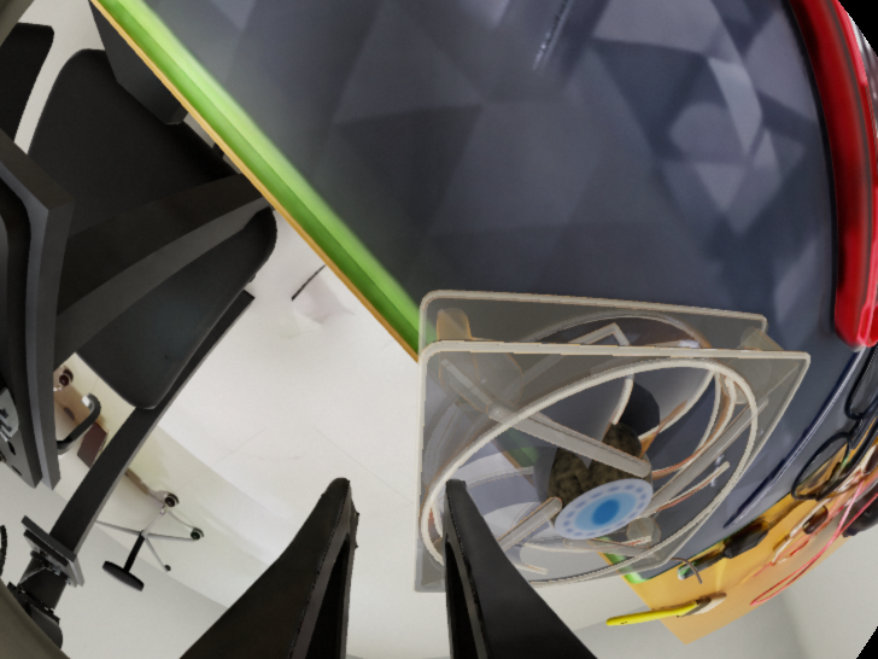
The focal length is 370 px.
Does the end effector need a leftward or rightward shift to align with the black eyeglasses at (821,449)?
right
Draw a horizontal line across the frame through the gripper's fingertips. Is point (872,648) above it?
no
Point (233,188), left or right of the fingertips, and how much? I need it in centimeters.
left 17.8
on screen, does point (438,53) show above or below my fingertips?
above
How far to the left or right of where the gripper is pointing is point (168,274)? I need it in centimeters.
left 18.8
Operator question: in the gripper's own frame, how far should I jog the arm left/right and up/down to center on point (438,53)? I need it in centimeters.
right 1.0, up 10.4
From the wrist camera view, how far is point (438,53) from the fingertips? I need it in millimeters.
107
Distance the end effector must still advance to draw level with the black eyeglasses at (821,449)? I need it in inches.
0.4
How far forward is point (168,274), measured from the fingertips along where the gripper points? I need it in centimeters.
18.1
